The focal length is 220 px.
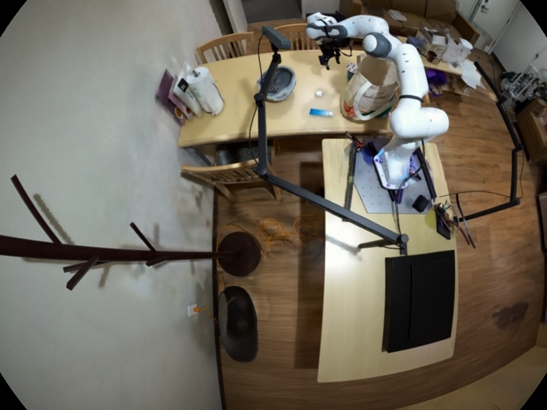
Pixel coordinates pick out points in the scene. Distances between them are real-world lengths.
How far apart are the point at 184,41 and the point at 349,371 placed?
2.292 metres

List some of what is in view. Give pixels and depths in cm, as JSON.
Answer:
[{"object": "chair", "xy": [249, 36], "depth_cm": 136.3}]

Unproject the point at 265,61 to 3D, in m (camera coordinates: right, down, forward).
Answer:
(-0.055, -1.023, 1.348)

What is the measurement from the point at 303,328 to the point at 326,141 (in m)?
1.452

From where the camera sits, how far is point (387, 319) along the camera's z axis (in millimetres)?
797

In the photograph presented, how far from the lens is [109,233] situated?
0.712 metres

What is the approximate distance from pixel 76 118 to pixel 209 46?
1.306 m

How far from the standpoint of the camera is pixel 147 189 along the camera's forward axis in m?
0.987

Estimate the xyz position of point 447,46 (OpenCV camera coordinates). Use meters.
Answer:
(1.868, -1.697, 1.395)

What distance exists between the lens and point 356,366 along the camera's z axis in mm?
803

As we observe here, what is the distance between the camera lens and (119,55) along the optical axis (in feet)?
2.201

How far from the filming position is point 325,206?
22.40 inches

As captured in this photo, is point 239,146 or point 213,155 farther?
point 213,155

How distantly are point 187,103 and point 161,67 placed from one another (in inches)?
11.80

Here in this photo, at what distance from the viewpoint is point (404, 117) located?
0.597 m

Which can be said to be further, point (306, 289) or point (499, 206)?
point (306, 289)

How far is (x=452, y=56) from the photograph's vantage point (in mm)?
1445

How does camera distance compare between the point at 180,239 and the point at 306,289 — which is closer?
the point at 180,239
